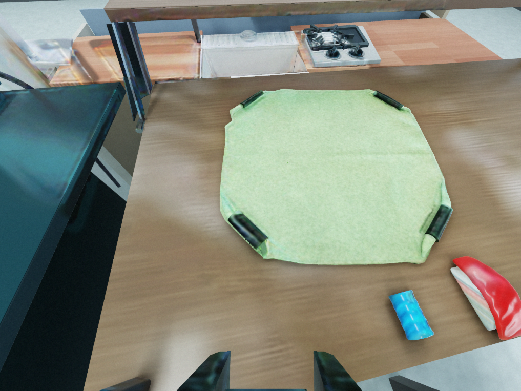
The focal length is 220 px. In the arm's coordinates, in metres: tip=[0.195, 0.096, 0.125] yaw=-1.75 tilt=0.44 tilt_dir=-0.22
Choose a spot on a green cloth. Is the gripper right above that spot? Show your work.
Green cloth: pixel (311, 148)
Spot straight below the gripper: (272, 354)
Error right in the picture ≈ 0.052 m
Error up in the picture ≈ 0.239 m
Picture right, in the arm's axes = (cos(yaw), sin(yaw)) = (cos(-1.75), sin(-1.75)) = (-0.178, -0.984)
Picture up, in the arm's axes = (-sin(yaw), cos(yaw)) = (0.984, -0.178)
Move = error right * picture right + error up * picture up = 0.052 * (-0.178, -0.984) + 0.239 * (0.984, -0.178) = (0.226, -0.094) m
New position = tip + move = (0.195, 0.096) + (0.226, -0.094) = (0.421, 0.002) m
Length of the move = sqrt(0.226^2 + (-0.094)^2) = 0.245 m
Lined up (within 0.02 m)? 0.245 >= 0.02, so no
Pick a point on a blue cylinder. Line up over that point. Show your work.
Blue cylinder: pixel (409, 311)
Spot straight below the gripper: (272, 354)
Error right in the picture ≈ 0.120 m
Error up in the picture ≈ 0.031 m
Picture right, in the arm's axes = (cos(yaw), sin(yaw)) = (cos(-1.75), sin(-1.75)) = (-0.178, -0.984)
Picture up, in the arm's axes = (-sin(yaw), cos(yaw)) = (0.984, -0.178)
Move = error right * picture right + error up * picture up = 0.120 * (-0.178, -0.984) + 0.031 * (0.984, -0.178) = (0.009, -0.124) m
New position = tip + move = (0.195, 0.096) + (0.009, -0.124) = (0.204, -0.028) m
Length of the move = sqrt(0.009^2 + (-0.124)^2) = 0.124 m
Lined up to begin with (within 0.02 m)? 0.124 >= 0.02, so no
